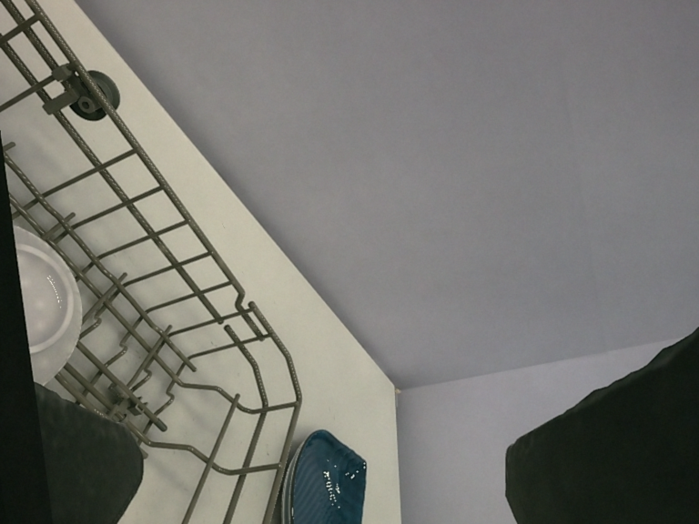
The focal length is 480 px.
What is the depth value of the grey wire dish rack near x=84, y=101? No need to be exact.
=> Around 12in.
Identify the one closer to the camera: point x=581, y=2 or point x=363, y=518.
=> Point x=581, y=2.
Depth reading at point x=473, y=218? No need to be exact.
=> Around 25in.
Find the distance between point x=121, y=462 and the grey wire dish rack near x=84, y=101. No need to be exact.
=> Around 11in.
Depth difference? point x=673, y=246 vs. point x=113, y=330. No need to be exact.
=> Around 12in.
